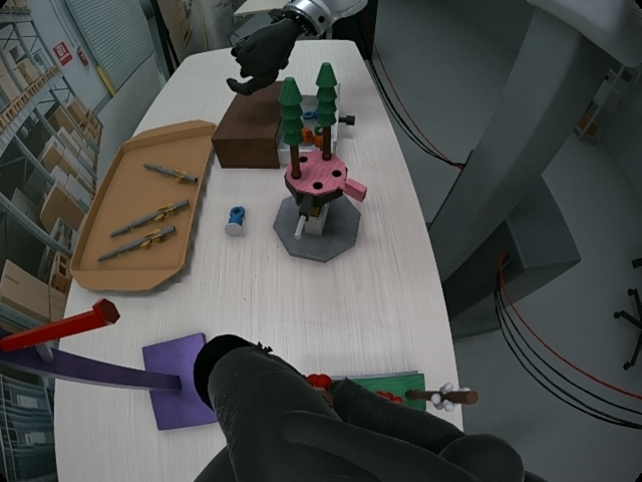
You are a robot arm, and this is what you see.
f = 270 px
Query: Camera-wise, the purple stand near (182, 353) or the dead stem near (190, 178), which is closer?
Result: The purple stand.
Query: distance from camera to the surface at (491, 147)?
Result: 46.4 centimeters.
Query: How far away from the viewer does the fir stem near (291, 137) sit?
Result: 27.3 centimeters.
